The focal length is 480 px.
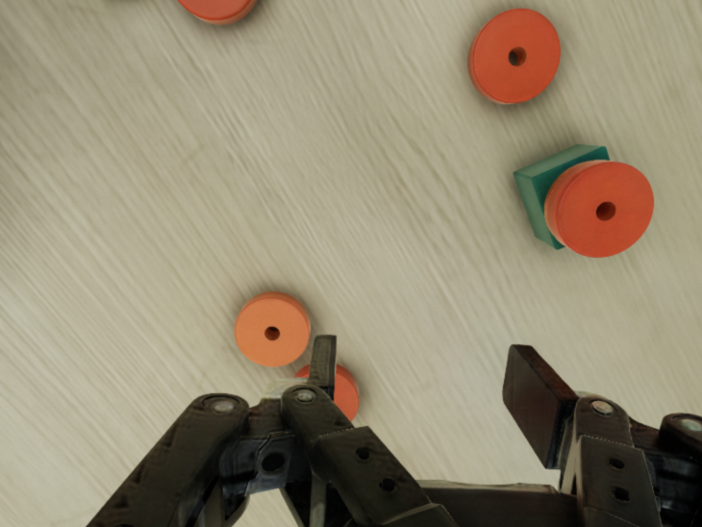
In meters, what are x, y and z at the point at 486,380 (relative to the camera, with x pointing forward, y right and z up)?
(0.252, 0.070, -0.061)

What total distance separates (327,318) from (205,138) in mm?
102

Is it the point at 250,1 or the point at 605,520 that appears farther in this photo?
the point at 250,1

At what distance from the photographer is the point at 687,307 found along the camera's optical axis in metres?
0.243

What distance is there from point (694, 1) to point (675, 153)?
6.2cm

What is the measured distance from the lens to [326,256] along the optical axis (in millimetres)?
233

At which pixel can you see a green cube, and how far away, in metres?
(537, 190), 0.201 metres

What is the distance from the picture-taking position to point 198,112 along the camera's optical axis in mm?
213

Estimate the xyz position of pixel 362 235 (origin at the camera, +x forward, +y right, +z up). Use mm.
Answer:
(230, 5, 13)

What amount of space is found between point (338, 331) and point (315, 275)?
0.031m

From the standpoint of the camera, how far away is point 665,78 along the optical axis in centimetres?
21.2

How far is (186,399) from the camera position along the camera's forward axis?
253 mm

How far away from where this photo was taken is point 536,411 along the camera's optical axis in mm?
140

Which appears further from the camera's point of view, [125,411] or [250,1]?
[125,411]

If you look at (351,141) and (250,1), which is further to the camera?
(351,141)

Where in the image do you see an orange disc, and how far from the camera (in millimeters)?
(284,313), 229 millimeters

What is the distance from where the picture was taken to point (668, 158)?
222 millimetres

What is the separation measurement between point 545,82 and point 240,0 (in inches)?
5.04

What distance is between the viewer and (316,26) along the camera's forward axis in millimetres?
205
